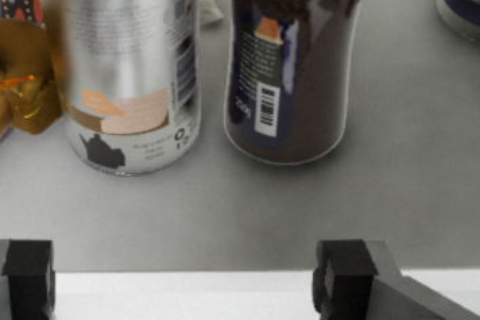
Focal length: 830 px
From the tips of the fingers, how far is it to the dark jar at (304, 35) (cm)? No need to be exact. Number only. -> 19
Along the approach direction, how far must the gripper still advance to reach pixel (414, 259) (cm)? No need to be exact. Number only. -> 16
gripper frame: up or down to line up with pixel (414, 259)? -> down
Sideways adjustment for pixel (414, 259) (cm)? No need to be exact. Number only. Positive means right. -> 12
